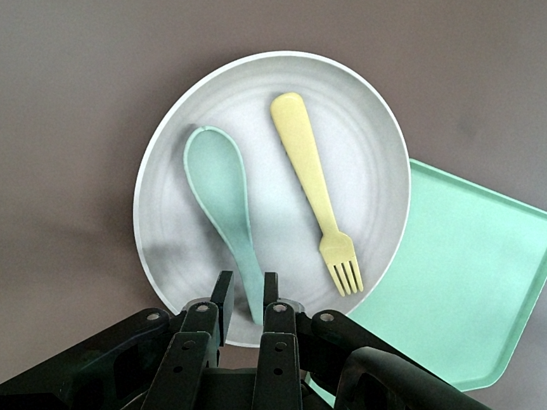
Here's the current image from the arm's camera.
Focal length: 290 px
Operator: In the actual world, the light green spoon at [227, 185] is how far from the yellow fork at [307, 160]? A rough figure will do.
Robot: 2 inches
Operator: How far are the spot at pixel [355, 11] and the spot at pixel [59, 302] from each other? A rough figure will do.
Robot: 11 inches
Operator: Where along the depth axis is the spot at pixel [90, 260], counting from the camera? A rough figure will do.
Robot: 7 inches
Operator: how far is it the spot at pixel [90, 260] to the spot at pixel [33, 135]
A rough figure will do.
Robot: 3 inches
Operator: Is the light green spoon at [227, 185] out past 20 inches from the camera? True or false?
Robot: false
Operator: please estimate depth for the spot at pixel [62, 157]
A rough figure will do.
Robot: 6 inches
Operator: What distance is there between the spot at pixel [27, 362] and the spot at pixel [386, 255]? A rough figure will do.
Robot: 10 inches
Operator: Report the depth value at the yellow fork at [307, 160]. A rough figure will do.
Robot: 8 inches
